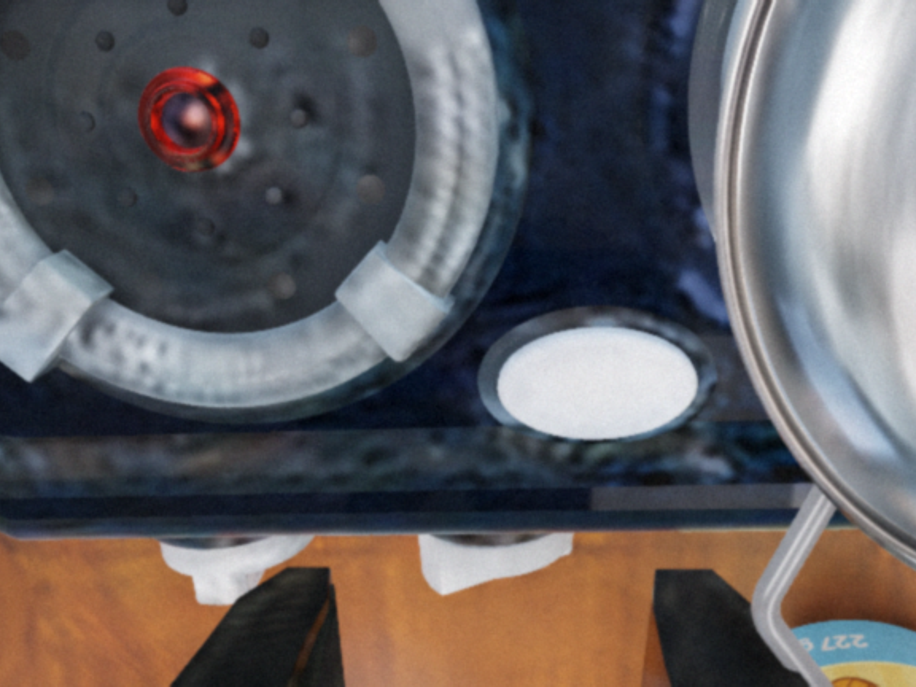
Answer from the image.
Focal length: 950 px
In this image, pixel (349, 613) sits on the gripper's left.
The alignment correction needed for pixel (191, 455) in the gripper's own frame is 0.047 m left and 0.016 m up.
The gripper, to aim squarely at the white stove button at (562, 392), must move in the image up.
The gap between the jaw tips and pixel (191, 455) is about 0.055 m.
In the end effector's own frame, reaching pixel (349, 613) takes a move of 0.032 m left, 0.042 m down and 0.062 m forward.
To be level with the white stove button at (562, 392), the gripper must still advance 0.018 m.
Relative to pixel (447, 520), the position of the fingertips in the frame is lower.
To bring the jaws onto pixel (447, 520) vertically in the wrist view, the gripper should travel 0.006 m up.
